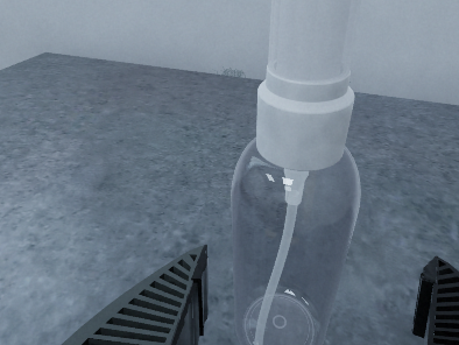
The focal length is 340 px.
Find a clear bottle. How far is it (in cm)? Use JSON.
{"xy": [281, 304], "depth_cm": 10.2}
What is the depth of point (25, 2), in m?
0.417
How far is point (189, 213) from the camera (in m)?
0.201
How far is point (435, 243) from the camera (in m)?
0.182
